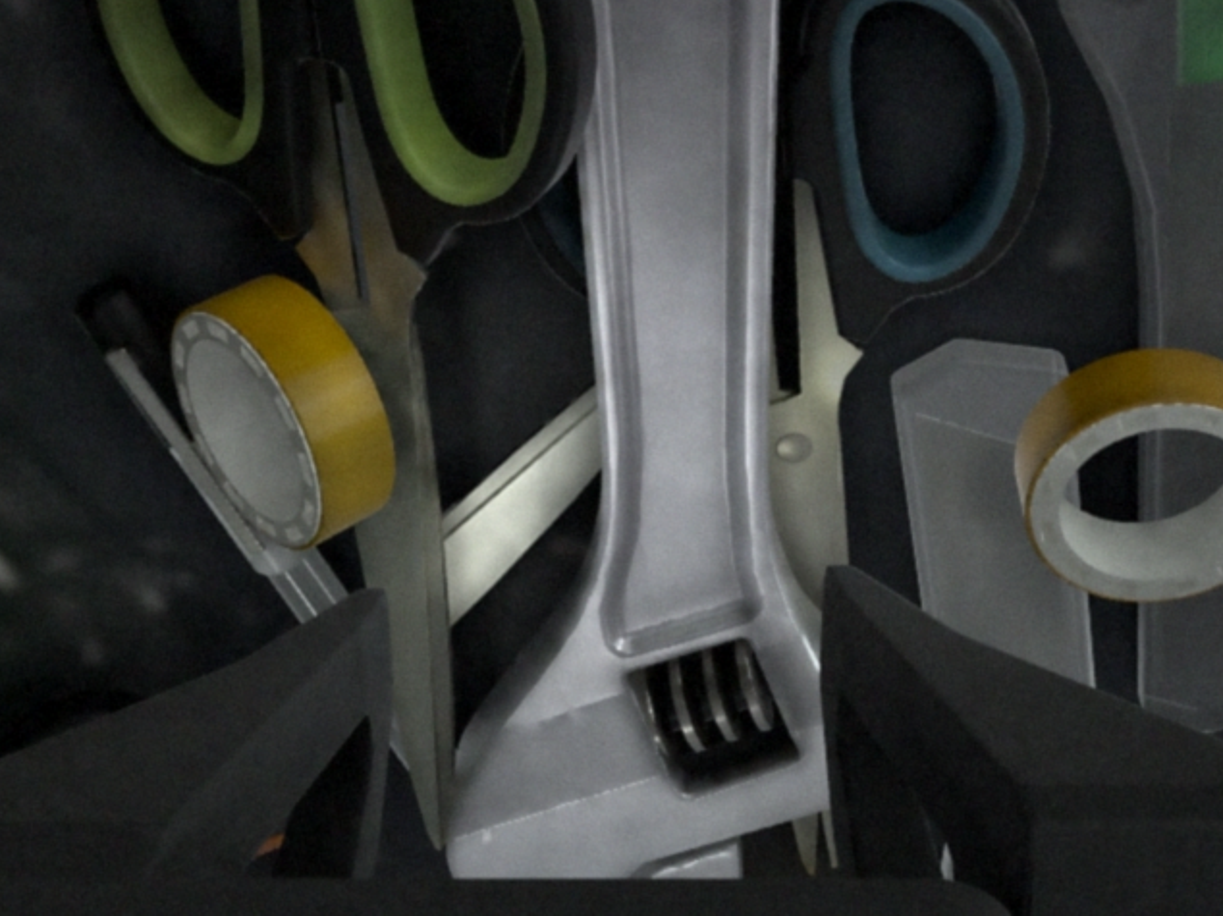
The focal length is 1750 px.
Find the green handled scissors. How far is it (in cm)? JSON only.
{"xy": [363, 4], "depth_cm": 19.7}
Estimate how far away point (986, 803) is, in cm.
11.1
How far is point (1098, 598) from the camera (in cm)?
26.9
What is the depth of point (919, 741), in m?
0.13
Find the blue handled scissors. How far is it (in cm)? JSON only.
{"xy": [838, 305], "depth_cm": 23.4}
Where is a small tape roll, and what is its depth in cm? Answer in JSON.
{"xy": [294, 475], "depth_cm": 24.4}
